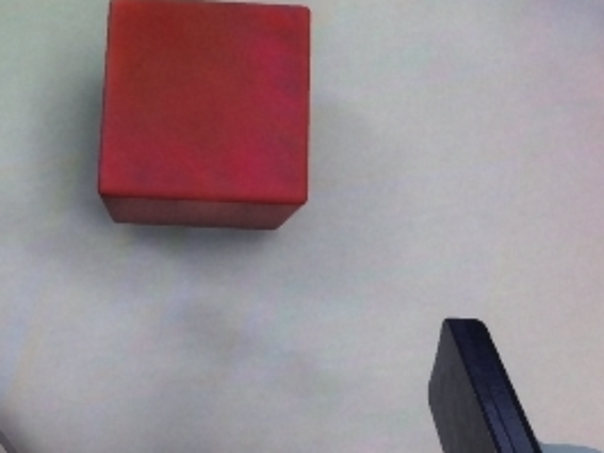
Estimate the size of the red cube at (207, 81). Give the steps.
True size ≈ 6.1 cm
Edge pixels: (200, 227), (211, 0)
Apparent size = √((211 − 200)² + (227 − 0)²) = 227 px
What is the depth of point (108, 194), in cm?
18.1
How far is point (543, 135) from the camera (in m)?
0.239
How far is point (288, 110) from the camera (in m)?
0.185
